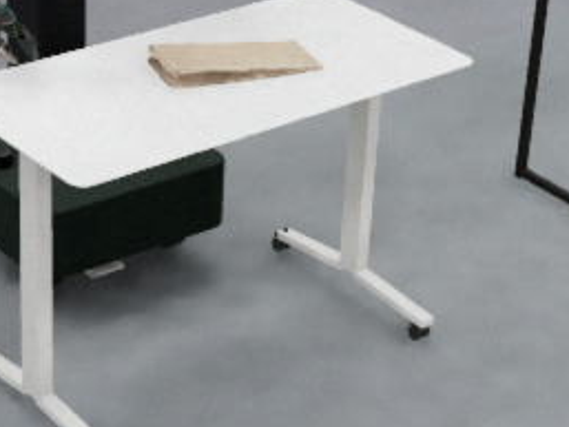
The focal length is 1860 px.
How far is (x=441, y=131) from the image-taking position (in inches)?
237.98

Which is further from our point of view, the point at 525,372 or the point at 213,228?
the point at 213,228

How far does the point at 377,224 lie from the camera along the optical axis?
547.3 cm

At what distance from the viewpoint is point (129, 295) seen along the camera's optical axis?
198.72 inches

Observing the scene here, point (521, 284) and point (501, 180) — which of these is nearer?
point (521, 284)

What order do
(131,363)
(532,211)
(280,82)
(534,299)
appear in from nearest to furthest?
1. (280,82)
2. (131,363)
3. (534,299)
4. (532,211)

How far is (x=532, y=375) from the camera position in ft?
15.81

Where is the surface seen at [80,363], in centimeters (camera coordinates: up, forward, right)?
(-38.0, 474.6, -51.5)

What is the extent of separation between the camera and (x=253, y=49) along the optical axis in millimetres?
4529

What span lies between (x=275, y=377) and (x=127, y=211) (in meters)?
0.60

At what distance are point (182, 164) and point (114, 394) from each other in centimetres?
72.8

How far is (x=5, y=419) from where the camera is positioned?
14.829 ft

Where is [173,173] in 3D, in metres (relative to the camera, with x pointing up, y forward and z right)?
(0.107, 5.002, -0.296)

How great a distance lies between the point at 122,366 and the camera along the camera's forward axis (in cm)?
474.8

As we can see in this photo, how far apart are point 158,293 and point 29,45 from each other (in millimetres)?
983

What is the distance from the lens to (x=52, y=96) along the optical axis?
4294 mm

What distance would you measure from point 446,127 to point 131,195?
1.51 metres

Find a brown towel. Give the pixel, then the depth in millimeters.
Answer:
(244, 56), 4485 millimeters
